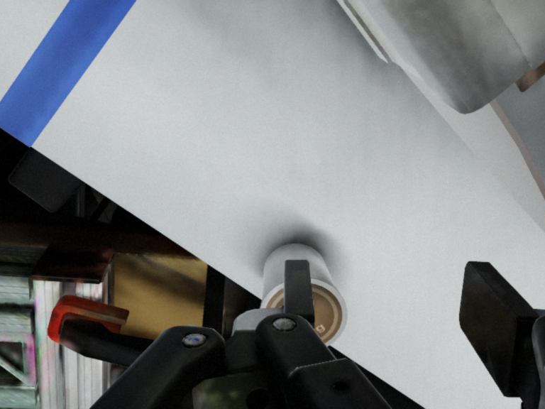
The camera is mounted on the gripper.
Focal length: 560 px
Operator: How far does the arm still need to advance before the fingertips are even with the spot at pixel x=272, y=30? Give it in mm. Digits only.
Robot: 137
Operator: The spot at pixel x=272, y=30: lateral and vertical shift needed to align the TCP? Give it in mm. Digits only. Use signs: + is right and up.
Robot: (-34, 76)
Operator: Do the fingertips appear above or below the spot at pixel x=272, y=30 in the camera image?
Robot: below
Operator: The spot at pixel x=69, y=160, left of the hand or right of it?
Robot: left
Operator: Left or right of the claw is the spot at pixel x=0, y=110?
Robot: left
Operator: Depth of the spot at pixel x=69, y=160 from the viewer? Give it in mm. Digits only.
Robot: 294
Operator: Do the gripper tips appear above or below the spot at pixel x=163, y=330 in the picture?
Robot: above
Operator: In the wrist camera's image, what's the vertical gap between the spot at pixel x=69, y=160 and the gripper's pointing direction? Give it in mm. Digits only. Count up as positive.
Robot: 11
